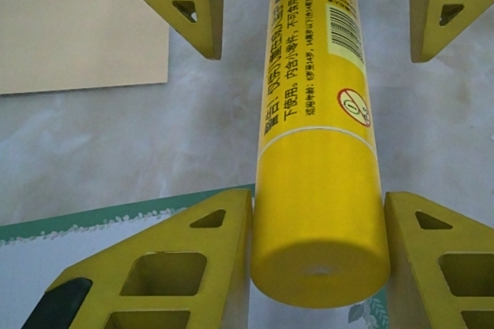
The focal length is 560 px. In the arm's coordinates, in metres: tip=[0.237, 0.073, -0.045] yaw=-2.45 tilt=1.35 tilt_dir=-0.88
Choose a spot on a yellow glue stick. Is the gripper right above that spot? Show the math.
Yellow glue stick: pixel (321, 60)
Where the gripper would land: (316, 224)
Error right in the picture: about 0.001 m
Error up in the picture: about 0.031 m
Picture right, in the arm's axes = (cos(yaw), sin(yaw)) = (cos(-2.45), sin(-2.45)) = (-0.770, -0.638)
Picture up, in the arm's axes = (-sin(yaw), cos(yaw)) = (0.638, -0.770)
Move = error right * picture right + error up * picture up = 0.001 * (-0.770, -0.638) + 0.031 * (0.638, -0.770) = (0.019, -0.025) m
New position = tip + move = (0.237, 0.073) + (0.019, -0.025) = (0.256, 0.048) m
Distance to move = sqrt(0.019^2 + (-0.025)^2) = 0.031 m
Lined up (within 0.02 m)? 0.031 >= 0.02, so no
